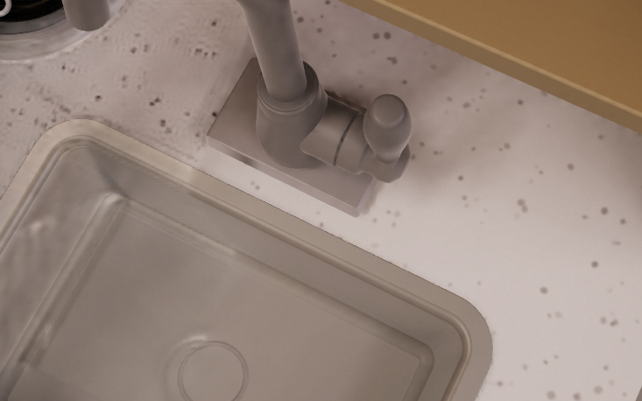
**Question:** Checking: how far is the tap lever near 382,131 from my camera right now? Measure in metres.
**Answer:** 0.408 m

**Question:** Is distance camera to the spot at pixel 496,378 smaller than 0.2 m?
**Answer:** no

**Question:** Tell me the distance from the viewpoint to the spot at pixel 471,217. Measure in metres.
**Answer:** 0.494 m

